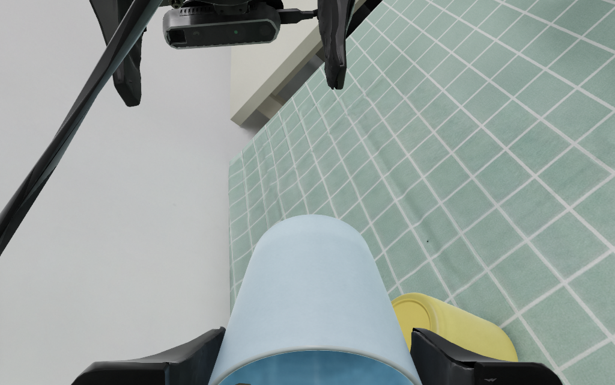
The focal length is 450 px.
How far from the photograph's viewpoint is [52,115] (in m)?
0.64

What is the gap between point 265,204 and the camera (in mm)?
728

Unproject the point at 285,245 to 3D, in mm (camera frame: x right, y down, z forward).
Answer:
(-9, 21, 183)

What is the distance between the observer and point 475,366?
112 mm

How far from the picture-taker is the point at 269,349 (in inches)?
5.29

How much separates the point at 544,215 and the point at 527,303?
0.244 feet

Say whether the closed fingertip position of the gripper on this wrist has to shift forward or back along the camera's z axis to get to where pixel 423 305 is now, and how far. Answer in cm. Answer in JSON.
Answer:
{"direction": "forward", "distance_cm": 11.9}

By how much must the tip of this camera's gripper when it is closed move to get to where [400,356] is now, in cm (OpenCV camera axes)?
(2.7, -1.3, -3.7)

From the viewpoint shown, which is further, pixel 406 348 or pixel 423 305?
pixel 423 305

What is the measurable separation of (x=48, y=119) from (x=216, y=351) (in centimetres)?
59.2

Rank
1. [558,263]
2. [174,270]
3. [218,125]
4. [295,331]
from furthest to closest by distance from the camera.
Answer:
[218,125], [174,270], [558,263], [295,331]

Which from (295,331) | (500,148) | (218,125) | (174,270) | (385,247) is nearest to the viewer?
(295,331)

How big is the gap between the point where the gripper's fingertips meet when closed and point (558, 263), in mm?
239

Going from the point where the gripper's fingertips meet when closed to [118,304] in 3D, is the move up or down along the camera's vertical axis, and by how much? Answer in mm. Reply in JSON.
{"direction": "down", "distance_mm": 61}

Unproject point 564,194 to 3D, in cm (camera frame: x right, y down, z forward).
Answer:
(20.4, 0.1, 35.9)

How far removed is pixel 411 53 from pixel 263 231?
13.18 inches

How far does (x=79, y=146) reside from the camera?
0.64 meters

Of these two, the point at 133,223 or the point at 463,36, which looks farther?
the point at 133,223

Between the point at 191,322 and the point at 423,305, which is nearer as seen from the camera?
the point at 423,305

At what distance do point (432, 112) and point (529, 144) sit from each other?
0.14 m

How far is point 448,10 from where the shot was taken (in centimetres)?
61.7

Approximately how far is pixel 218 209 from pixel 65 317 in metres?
0.36

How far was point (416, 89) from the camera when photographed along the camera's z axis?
0.58 metres

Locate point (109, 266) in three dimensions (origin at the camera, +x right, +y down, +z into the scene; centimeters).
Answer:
(-23.6, 8.7, 53.8)

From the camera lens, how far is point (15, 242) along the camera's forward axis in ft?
1.54

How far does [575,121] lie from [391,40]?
1.208 feet

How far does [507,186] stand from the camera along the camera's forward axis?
1.318 feet
